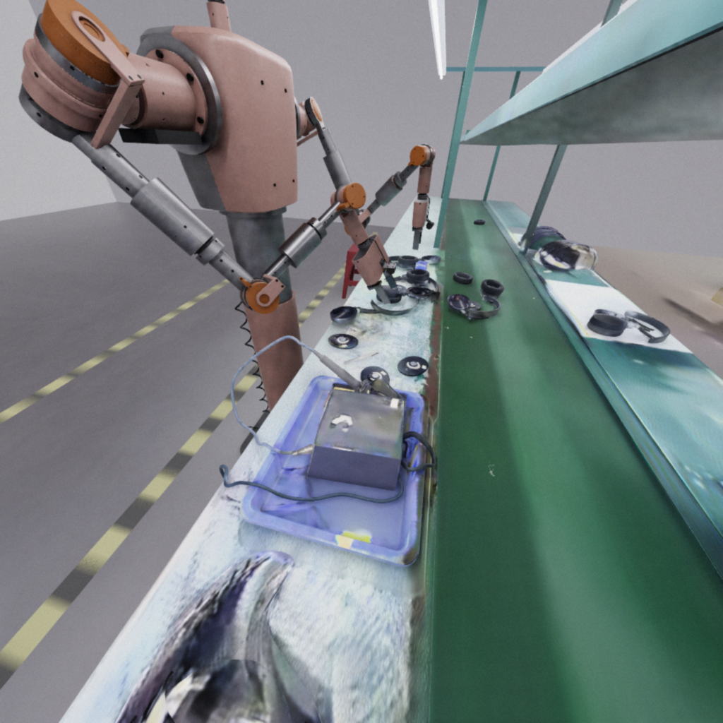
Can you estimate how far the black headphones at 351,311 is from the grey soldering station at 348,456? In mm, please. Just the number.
659

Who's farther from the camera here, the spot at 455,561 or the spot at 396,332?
spot at 396,332

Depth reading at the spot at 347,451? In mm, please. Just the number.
458

